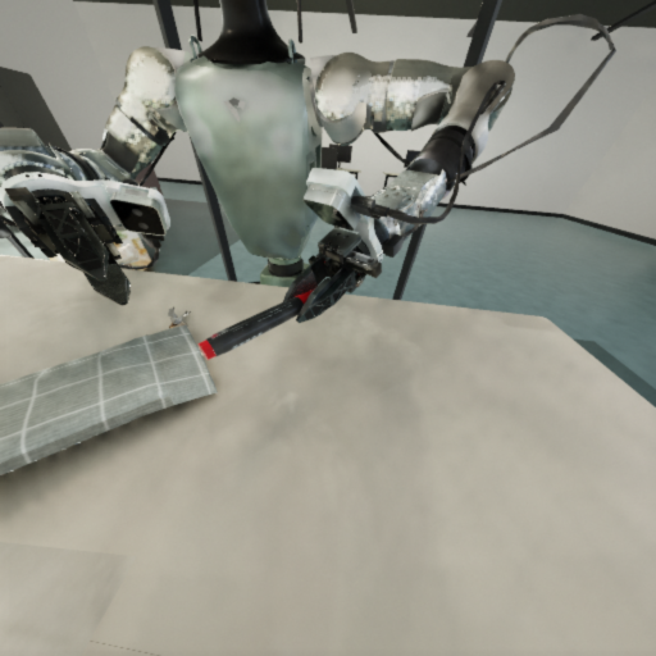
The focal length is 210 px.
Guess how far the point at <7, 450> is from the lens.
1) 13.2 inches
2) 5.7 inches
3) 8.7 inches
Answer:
2) 5.7 inches
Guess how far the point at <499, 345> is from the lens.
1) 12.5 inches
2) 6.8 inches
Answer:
1) 12.5 inches
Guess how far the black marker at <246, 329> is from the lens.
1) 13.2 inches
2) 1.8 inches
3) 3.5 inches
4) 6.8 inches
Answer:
4) 6.8 inches
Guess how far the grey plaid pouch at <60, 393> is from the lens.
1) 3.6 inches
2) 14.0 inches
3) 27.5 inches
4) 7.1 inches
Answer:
4) 7.1 inches
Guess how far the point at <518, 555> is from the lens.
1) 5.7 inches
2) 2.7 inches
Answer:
1) 5.7 inches
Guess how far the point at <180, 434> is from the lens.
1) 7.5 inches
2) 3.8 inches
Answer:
1) 7.5 inches
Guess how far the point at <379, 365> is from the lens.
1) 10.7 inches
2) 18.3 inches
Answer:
1) 10.7 inches
